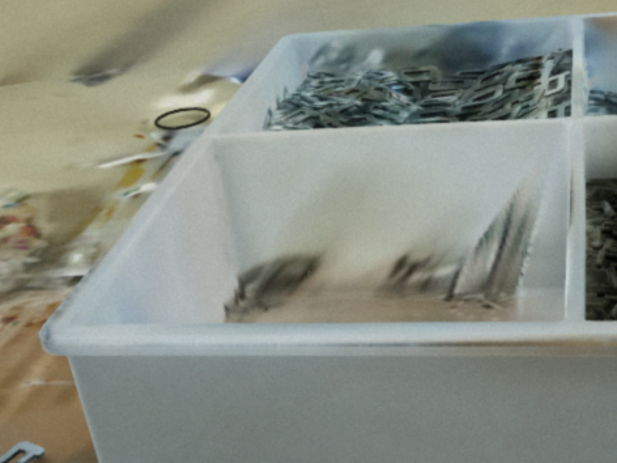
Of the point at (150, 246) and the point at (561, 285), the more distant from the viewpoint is the point at (561, 285).
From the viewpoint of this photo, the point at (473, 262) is 242 mm away.
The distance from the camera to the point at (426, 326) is 159 mm.
